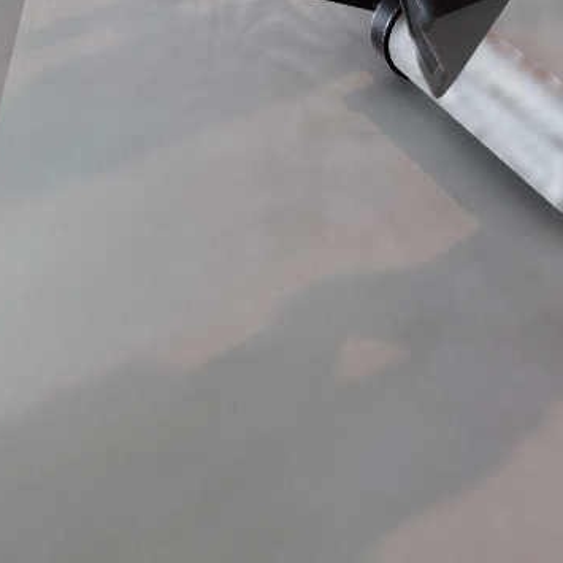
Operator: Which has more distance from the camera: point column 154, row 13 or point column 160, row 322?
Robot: point column 154, row 13
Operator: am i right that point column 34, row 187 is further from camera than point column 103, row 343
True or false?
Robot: true
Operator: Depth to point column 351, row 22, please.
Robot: ~41.9 centimeters
